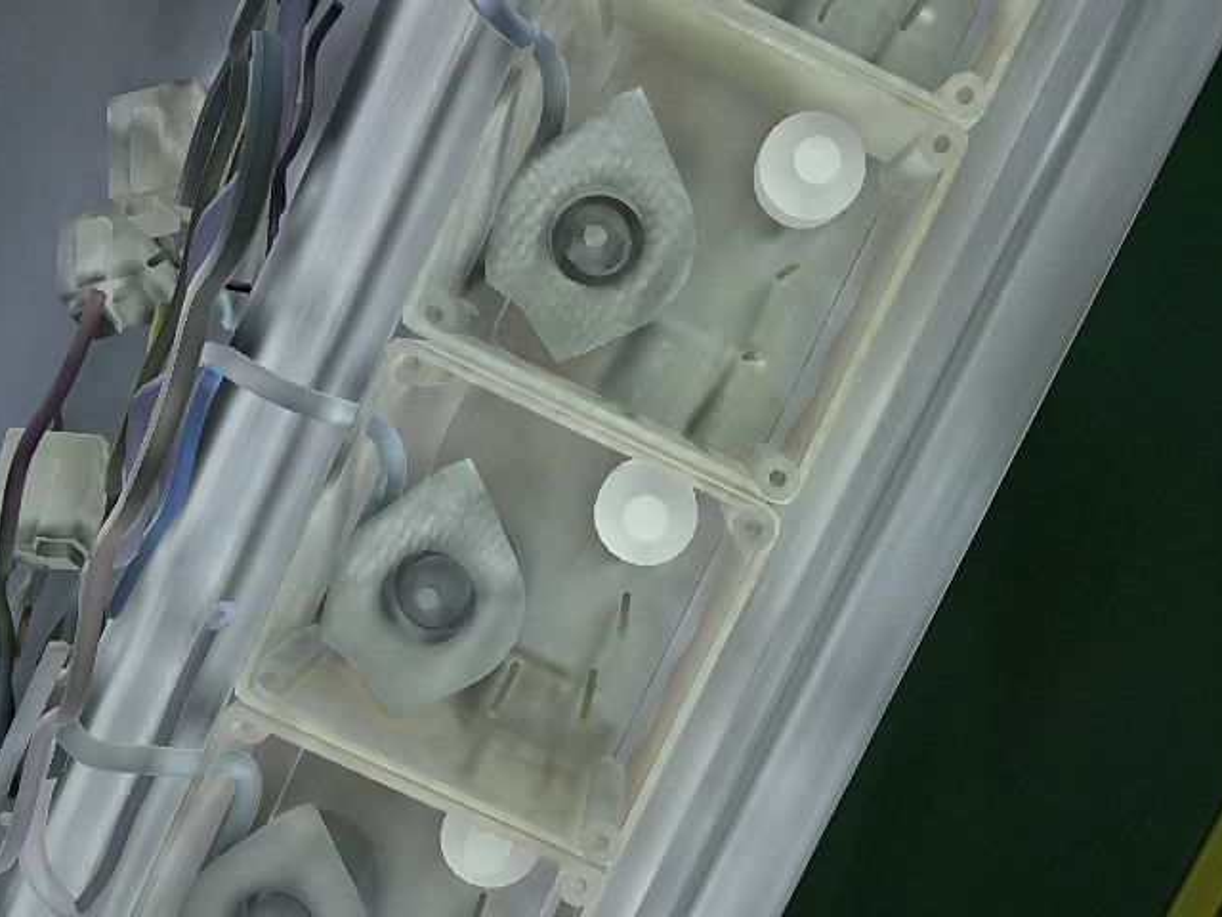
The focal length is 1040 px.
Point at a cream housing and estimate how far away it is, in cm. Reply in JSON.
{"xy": [701, 153], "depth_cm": 14.5}
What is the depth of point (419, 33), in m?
0.142
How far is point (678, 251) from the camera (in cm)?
12.9
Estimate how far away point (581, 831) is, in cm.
13.0
